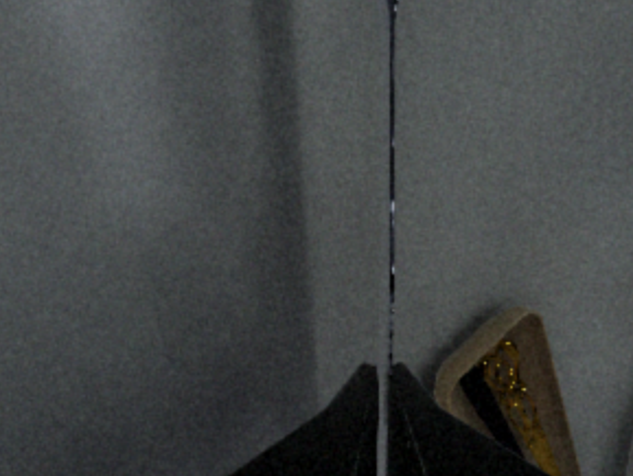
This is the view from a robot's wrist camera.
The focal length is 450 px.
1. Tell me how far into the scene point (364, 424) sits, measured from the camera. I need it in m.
0.054
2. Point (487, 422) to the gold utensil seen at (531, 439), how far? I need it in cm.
2.9
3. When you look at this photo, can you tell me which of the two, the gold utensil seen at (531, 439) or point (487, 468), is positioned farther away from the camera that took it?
gold utensil seen at (531, 439)
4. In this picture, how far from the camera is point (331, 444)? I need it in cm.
4.7
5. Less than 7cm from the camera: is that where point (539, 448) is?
No
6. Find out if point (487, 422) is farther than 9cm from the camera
Yes
